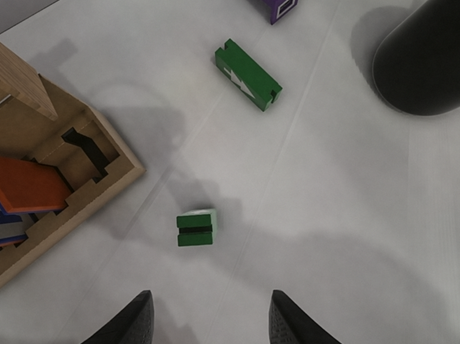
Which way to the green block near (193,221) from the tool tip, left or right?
left
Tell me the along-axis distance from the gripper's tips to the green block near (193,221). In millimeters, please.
53
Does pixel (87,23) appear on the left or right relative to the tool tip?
left
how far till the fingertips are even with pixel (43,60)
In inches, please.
6.4
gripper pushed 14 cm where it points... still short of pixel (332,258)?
No
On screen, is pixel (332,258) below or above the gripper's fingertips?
Above
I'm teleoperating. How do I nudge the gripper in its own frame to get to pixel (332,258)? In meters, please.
right: 0.110, down: 0.029 and forward: 0.107
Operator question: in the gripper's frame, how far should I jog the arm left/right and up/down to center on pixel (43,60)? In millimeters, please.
left: 186 and up: 169
